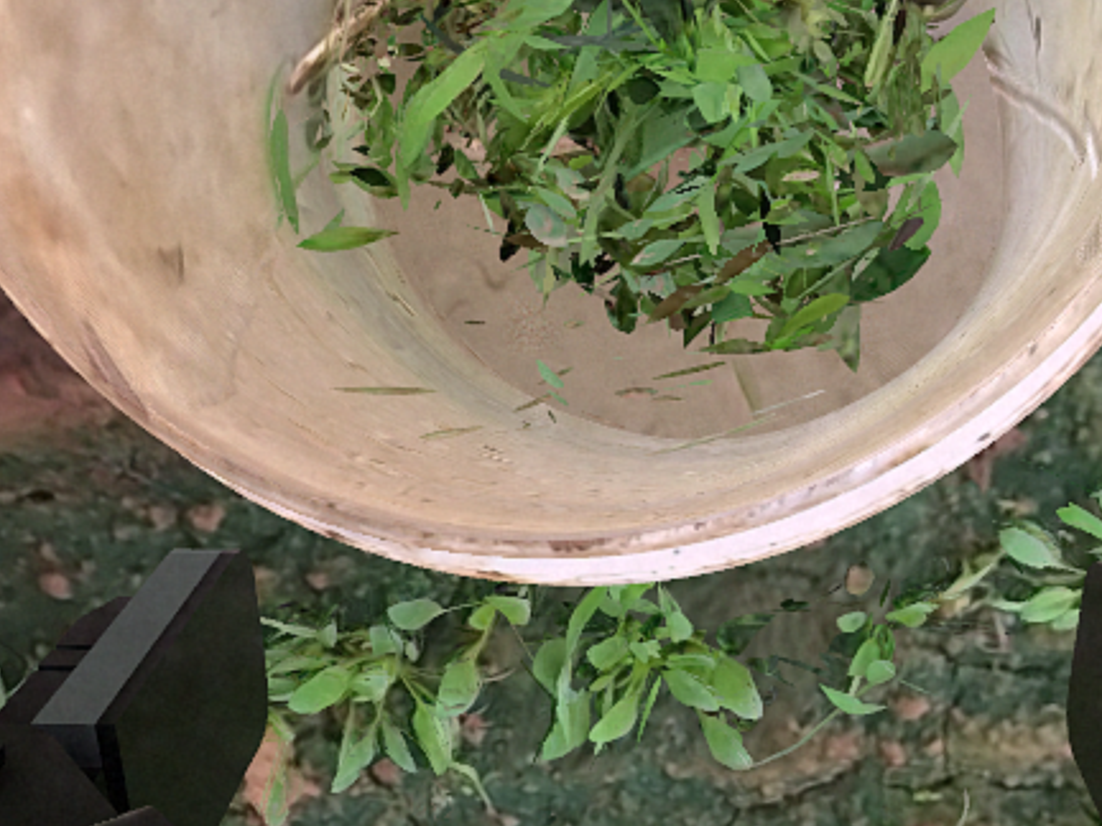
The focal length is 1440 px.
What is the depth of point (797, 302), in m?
0.46
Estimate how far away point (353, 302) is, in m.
0.43
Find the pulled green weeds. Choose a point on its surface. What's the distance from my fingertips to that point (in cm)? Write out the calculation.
Where the fingertips would meet: pixel (669, 613), depth ≈ 15.6 cm
Pulled green weeds: pixel (809, 233), depth ≈ 45.4 cm
Ahead = object depth - fingertip depth = 45.4 - 15.6 = 29.8 cm
Right of the fingertips ≈ 4.0 cm
Down from the fingertips ≈ -11.1 cm
Distance = √(ahead² + right² + down²) = √(29.8² + 4.0² + (-11.1)²) = 32.1 cm
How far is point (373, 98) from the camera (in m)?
0.47
